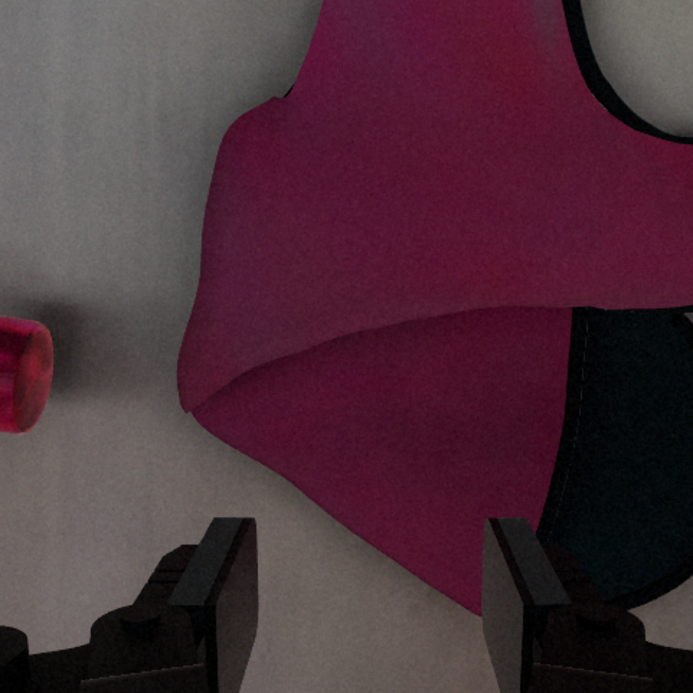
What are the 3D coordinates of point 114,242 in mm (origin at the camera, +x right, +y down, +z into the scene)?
(-65, -29, 259)

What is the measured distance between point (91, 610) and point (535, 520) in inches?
5.62

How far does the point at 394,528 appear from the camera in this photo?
0.251m

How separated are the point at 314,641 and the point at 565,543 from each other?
0.283ft

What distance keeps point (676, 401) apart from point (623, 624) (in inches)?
6.52

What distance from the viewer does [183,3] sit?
0.804 ft

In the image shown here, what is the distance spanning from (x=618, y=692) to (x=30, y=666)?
7.1 cm

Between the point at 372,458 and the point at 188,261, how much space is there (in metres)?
0.078

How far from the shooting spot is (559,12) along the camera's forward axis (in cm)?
22.3

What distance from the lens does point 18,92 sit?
0.824ft

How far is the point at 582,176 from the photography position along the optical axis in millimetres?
218

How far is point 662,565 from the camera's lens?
27.2 centimetres

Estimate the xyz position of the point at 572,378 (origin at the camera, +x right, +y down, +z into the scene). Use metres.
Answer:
(0.062, 0.009, 0.241)

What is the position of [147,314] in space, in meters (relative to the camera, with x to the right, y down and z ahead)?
(-0.057, -0.009, 0.263)

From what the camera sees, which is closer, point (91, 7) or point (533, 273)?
point (533, 273)

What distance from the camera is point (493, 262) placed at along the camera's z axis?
218mm

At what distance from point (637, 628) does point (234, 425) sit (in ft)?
0.463

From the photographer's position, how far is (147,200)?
256 mm

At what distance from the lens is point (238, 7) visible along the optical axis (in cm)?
24.5
